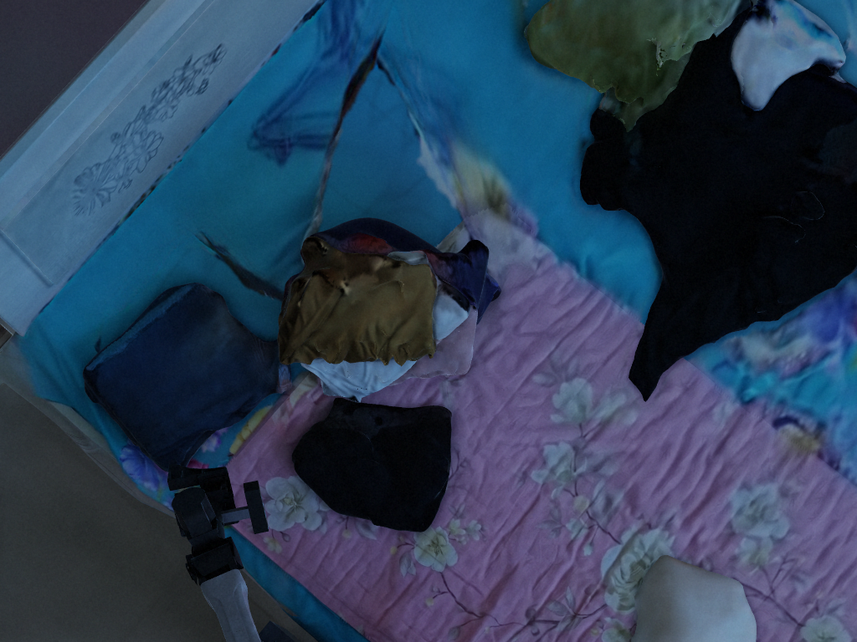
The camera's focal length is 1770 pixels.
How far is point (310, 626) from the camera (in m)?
3.167
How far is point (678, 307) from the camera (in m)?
3.222
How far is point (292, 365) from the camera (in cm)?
321.3
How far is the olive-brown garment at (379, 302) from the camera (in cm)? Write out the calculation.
Actual span ≈ 27.2 cm
Edges: (282, 300), (433, 304)
Span in pixels = √((433 - 282)² + (304 - 300)²) = 151 px
Depth = focal length × actual span / span in pixels = 1770 × 27.2 / 151 = 318.8 cm
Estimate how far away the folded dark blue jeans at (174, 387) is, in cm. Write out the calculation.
Actual span ≈ 28.7 cm
Edges: (125, 434), (243, 324)
Span in pixels = √((243 - 125)² + (434 - 324)²) = 161 px
Depth = focal length × actual span / span in pixels = 1770 × 28.7 / 161 = 315.5 cm
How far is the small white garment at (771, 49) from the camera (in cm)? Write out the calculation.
Actual span ≈ 20.3 cm
Edges: (731, 63), (832, 30)
Span in pixels = √((832 - 731)² + (63 - 30)²) = 106 px
Depth = focal length × actual span / span in pixels = 1770 × 20.3 / 106 = 339.0 cm
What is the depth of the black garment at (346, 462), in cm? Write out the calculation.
Actual span ≈ 28.0 cm
Edges: (291, 458), (449, 470)
Span in pixels = √((449 - 291)² + (470 - 458)²) = 158 px
Depth = focal length × actual span / span in pixels = 1770 × 28.0 / 158 = 313.7 cm
